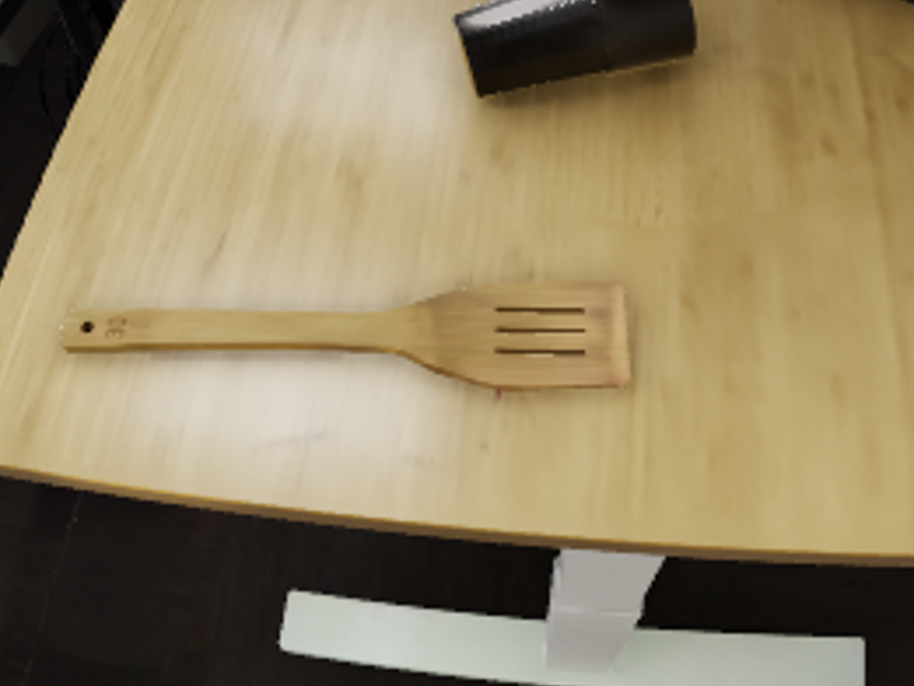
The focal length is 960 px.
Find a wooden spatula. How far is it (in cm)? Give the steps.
Pixel: (471, 327)
Opposite edges: (59, 336), (625, 336)
Apparent size = 625 - 59 = 566 px
Real size ≈ 29.8 cm
Depth = focal length * real size / apparent size = 960 * 29.8 / 566 = 50.5 cm
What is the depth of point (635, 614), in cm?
79.2
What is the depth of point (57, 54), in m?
1.736
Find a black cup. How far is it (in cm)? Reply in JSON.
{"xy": [506, 50], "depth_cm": 52.1}
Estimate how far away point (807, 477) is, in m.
0.433
